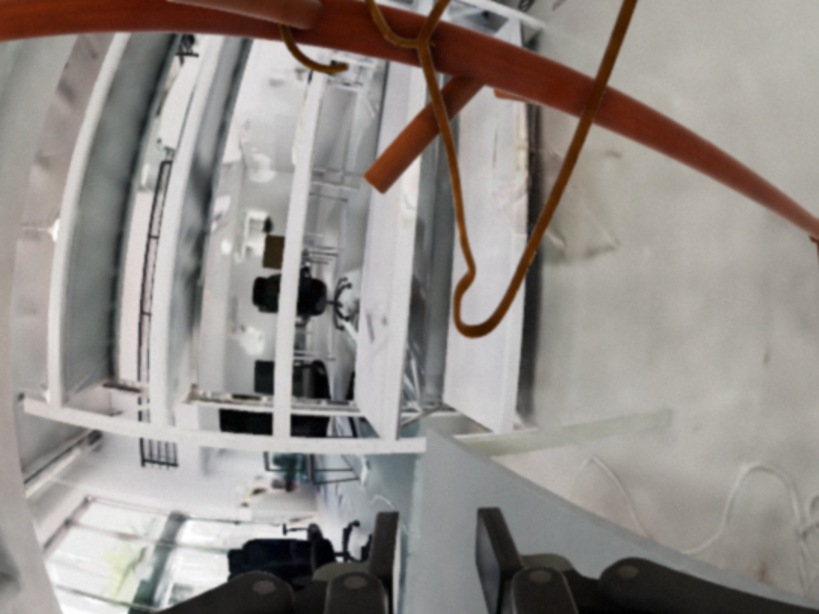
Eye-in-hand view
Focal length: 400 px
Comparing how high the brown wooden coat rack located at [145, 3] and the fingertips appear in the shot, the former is higher.
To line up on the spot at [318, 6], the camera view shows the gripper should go up.
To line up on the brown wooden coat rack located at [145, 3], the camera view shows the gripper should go up.
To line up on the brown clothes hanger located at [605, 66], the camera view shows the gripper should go up.
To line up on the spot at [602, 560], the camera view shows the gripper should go down.
